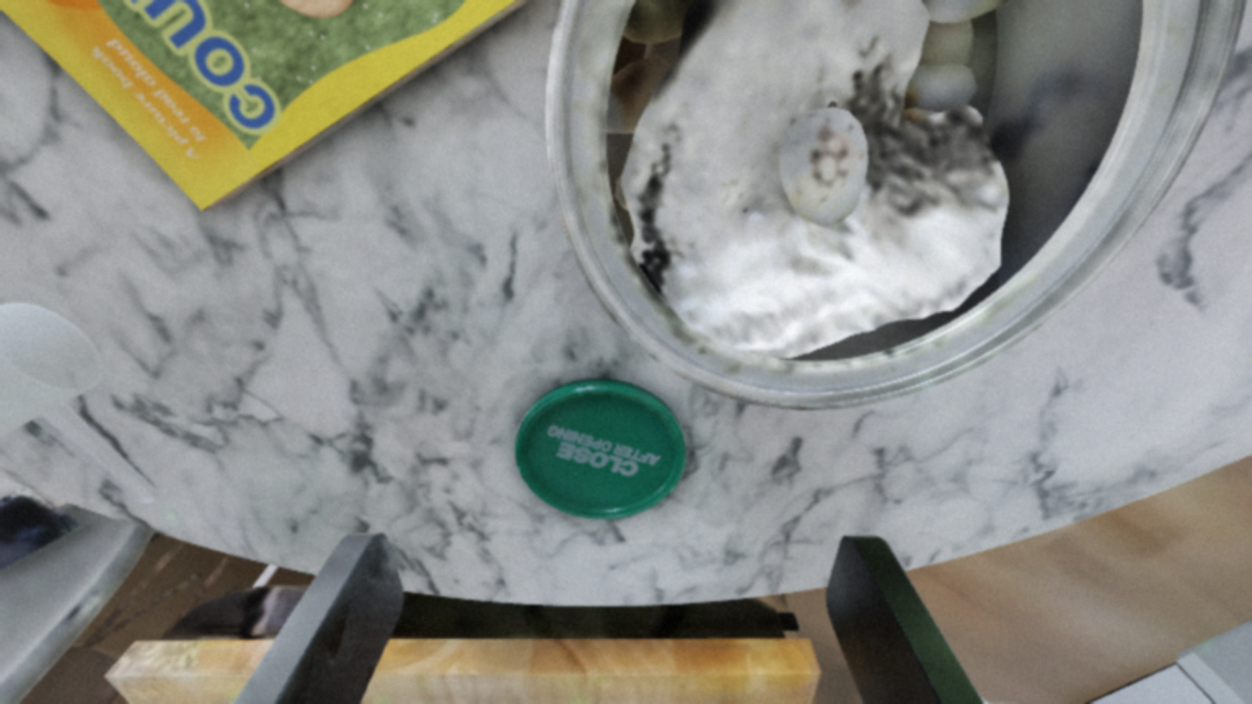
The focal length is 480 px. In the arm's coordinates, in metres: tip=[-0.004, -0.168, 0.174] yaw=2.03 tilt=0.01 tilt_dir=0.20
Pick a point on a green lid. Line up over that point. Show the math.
Green lid: at (602, 426)
Spot straight below the gripper: (622, 300)
Offset right in the picture: about -0.010 m
Offset up in the picture: about -0.064 m
Picture right, in the arm's axes = (cos(yaw), sin(yaw)) = (cos(2.03), sin(2.03)) = (-0.443, 0.896)
Picture up, in the arm's axes = (-sin(yaw), cos(yaw)) = (-0.896, -0.443)
Move = offset right * picture right + offset up * picture up = -0.010 * (-0.443, 0.896) + (-0.064) * (-0.896, -0.443) = (0.062, 0.019) m
New position = tip + move = (-0.004, -0.168) + (0.062, 0.019) = (0.058, -0.149) m
Length of the move = sqrt(0.062^2 + 0.019^2) = 0.065 m
Already lined up (within 0.02 m)? 0.065 >= 0.02, so no
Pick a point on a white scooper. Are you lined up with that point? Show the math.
White scooper: at (44, 362)
Spot straight below the gripper: (622, 300)
Offset right in the picture: about -0.243 m
Offset up in the picture: about -0.019 m
Picture right, in the arm's axes = (cos(yaw), sin(yaw)) = (cos(2.03), sin(2.03)) = (-0.443, 0.896)
Picture up, in the arm's axes = (-sin(yaw), cos(yaw)) = (-0.896, -0.443)
Move = offset right * picture right + offset up * picture up = -0.243 * (-0.443, 0.896) + (-0.019) * (-0.896, -0.443) = (0.125, -0.209) m
New position = tip + move = (-0.004, -0.168) + (0.125, -0.209) = (0.121, -0.377) m
Length of the move = sqrt(0.125^2 + (-0.209)^2) = 0.244 m
Lined up (within 0.02 m)? 0.244 >= 0.02, so no
